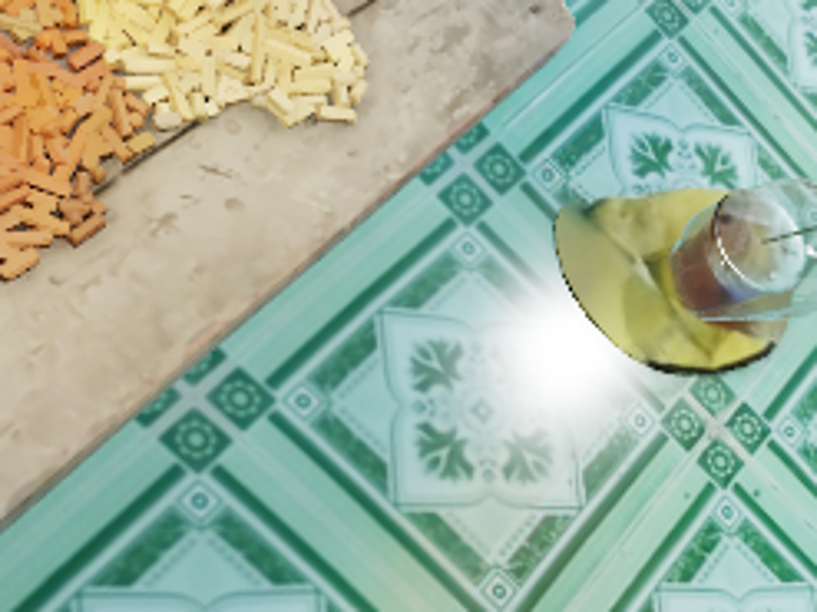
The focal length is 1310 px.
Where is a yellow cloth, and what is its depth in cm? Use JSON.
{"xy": [626, 296], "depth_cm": 112.0}
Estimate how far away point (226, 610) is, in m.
0.895
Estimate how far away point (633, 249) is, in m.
1.134
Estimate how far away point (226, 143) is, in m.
0.647
